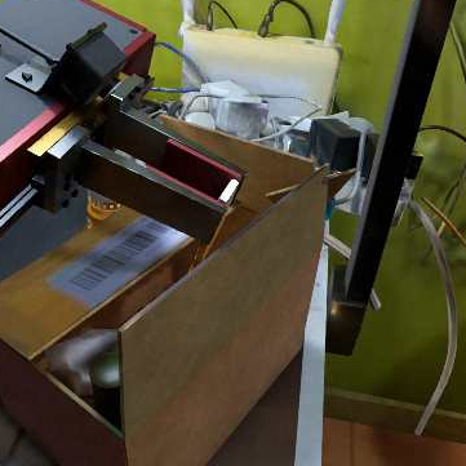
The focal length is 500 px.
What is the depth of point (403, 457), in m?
1.078
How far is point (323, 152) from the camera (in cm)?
55.3
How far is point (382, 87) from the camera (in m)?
0.716
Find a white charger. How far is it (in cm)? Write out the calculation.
Pixel: (229, 116)
Edges: (215, 112), (268, 112)
Apparent span = 268 - 215 = 53 px
Physical span ≈ 5.9 cm
Distance from the camera = focal length · physical span / apparent span = 500 · 5.9 / 53 = 55.7 cm
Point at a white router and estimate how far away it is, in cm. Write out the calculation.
Pixel: (208, 48)
Edges: (179, 29), (340, 45)
Apparent span = √((340 - 179)² + (45 - 29)²) = 162 px
Physical span ≈ 20.6 cm
Distance from the camera = focal length · physical span / apparent span = 500 · 20.6 / 162 = 63.6 cm
